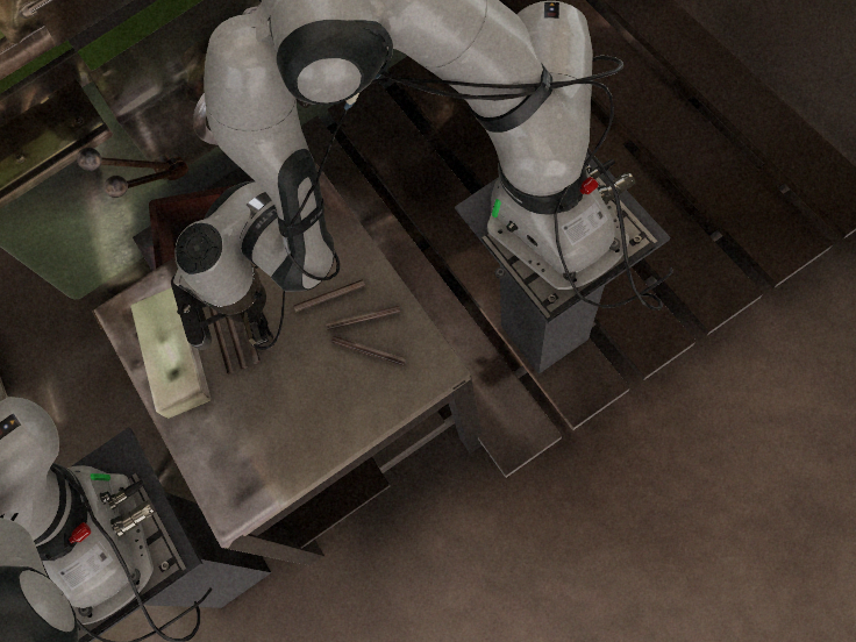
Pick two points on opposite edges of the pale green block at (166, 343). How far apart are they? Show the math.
Real size ≈ 19.8 cm
Edges: (154, 295), (185, 411)
Size in pixels = √((185 - 154)² + (411 - 295)²) = 120 px
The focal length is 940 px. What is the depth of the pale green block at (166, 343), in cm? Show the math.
Depth = focal length × real size / size in pixels = 940 × 19.8 / 120 = 155.1 cm
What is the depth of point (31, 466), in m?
1.10
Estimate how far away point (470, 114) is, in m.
2.32
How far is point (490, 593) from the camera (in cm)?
200.4
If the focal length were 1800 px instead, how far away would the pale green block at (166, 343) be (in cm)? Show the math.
Depth = focal length × real size / size in pixels = 1800 × 19.8 / 120 = 297.0 cm
